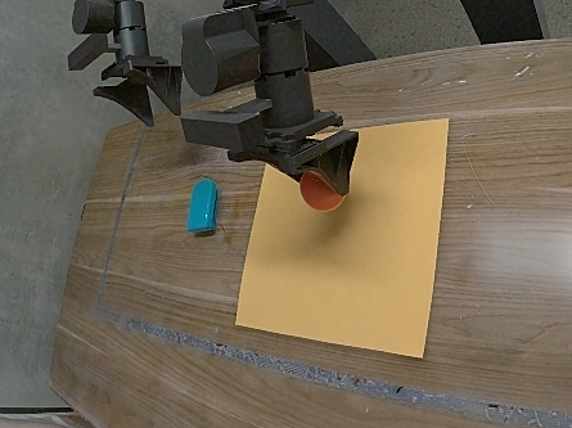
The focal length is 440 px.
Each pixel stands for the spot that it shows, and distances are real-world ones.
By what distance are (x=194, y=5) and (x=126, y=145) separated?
2.134 feet

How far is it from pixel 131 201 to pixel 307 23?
0.571 metres

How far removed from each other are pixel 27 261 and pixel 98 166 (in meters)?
0.324

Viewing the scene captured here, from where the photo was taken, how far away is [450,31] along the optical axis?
1621 mm

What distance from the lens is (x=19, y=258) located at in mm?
997

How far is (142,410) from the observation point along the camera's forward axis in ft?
2.430

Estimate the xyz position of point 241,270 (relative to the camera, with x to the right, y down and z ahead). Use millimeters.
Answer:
(-70, 87, 682)

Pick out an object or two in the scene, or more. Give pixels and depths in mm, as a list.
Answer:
- teal rounded case (205, 190): 752 mm

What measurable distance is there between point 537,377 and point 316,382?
276 millimetres

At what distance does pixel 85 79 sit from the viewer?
3.716 feet

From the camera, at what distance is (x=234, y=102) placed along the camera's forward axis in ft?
2.742

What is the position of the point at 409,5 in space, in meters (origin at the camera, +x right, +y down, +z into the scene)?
(0.536, -0.955, 1.802)

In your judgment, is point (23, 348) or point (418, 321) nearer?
point (418, 321)

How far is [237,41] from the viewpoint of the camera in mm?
359

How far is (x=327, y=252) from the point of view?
589mm

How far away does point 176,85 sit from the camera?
26.87 inches

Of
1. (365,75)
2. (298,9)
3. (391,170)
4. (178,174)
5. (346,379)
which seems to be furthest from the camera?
(298,9)
